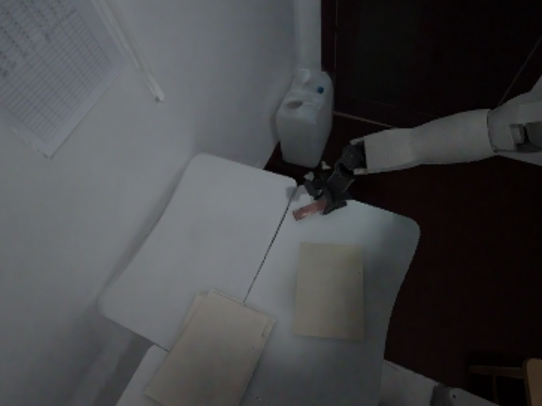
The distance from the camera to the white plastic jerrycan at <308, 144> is 178.9 centimeters.
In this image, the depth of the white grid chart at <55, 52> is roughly 67.8 centimeters.
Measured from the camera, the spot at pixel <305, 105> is 170.2 centimeters away.
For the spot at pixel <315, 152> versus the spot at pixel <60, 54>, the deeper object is the spot at pixel <315, 152>.
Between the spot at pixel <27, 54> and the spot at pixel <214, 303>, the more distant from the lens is the spot at pixel <214, 303>.
